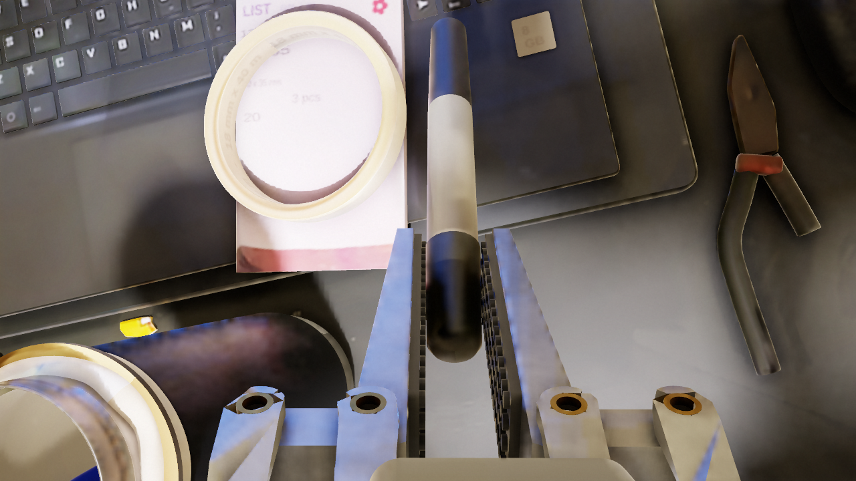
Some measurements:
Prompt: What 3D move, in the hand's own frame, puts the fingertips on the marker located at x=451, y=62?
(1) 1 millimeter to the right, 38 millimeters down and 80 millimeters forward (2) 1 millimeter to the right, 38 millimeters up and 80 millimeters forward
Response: 2

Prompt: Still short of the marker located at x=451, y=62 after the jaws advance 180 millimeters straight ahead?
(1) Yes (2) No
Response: 2

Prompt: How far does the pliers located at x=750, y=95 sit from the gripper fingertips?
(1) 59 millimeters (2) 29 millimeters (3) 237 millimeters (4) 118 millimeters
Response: 3

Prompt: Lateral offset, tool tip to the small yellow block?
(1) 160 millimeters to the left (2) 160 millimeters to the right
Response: 1

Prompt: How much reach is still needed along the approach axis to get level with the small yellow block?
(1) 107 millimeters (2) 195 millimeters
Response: 2

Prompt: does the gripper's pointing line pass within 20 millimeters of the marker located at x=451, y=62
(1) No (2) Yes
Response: 1

